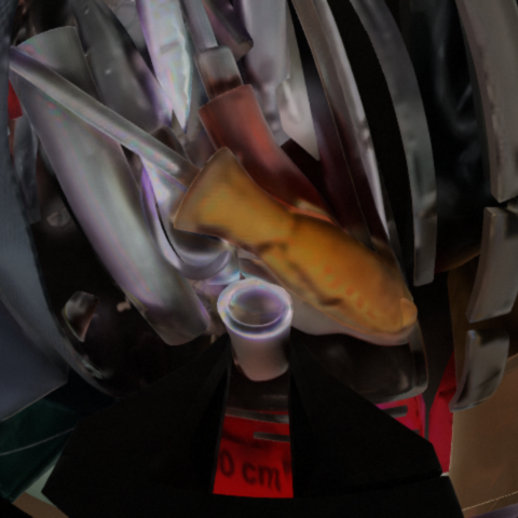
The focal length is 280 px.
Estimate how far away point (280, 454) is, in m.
0.131
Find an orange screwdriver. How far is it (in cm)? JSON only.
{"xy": [332, 259], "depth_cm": 7.2}
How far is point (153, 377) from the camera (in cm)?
17.4
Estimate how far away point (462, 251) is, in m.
0.103
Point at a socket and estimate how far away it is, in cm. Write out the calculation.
Pixel: (260, 346)
Edges: (227, 330), (290, 330)
Apparent span = 290 - 227 = 63 px
Real span ≈ 2.2 cm
Distance = focal length * real span / apparent span = 280 * 2.2 / 63 = 9.8 cm
